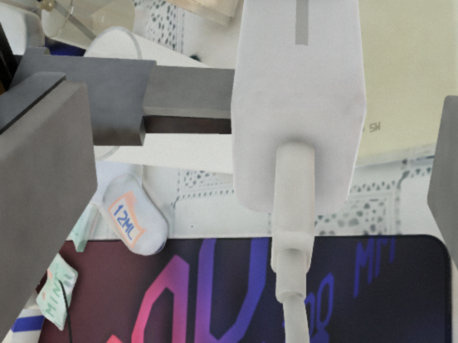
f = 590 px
Would a 2 cm slot accommodate the white bottle at <150, 234> widthwise? Write 1 for yes and 0 for no.
0
If you stretched a string from the white bottle at <150, 234> straight to the green sachet at <60, 271>, how long would it be? I need it in cm. Tell me briefly.
Looks like 17.1 cm.
Estimate the distance between the camera and the green sachet at <60, 271>. I need it in cm. Tell me briefly.
Around 59.7 cm.
